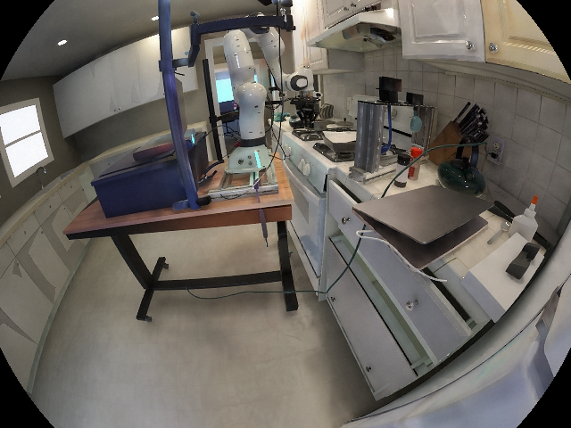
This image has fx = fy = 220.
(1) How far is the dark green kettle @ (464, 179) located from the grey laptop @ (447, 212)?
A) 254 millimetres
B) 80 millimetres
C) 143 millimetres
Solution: A)
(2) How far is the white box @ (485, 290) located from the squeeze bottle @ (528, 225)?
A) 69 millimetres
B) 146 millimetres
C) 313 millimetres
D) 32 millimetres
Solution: C)
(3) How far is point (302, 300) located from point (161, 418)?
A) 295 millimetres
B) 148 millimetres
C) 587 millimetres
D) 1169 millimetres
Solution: D)
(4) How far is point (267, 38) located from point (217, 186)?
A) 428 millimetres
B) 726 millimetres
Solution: B)
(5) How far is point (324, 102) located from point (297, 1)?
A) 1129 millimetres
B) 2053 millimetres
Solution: A)
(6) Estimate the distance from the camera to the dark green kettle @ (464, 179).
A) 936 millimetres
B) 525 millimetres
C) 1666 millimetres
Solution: B)
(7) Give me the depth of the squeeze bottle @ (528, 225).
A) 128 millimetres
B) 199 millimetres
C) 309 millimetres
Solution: C)
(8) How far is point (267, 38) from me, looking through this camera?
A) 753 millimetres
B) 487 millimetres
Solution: A)
